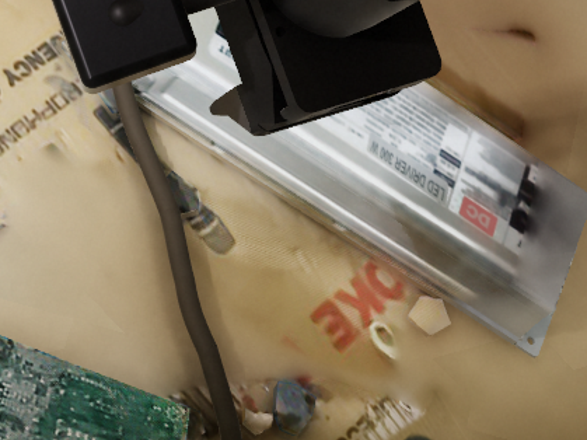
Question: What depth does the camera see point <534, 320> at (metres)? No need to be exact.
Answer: around 1.5 m

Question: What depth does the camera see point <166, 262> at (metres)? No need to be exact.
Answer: around 1.4 m

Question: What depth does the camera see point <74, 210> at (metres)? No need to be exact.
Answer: around 1.4 m

